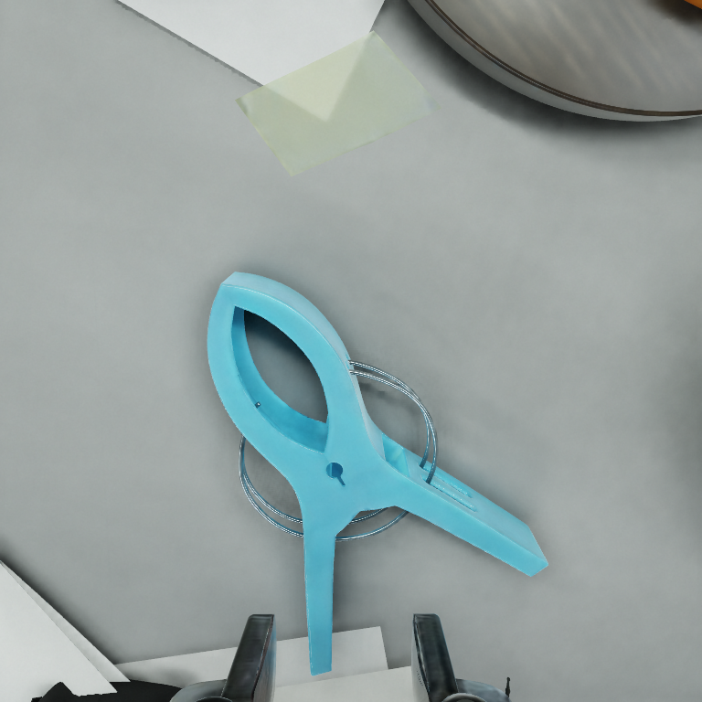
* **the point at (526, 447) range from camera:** 19.7 centimeters
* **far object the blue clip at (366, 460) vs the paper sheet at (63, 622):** the paper sheet
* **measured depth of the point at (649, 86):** 15.4 centimeters
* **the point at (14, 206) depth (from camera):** 17.5 centimeters
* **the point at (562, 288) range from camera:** 18.4 centimeters
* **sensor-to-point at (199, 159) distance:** 17.3 centimeters
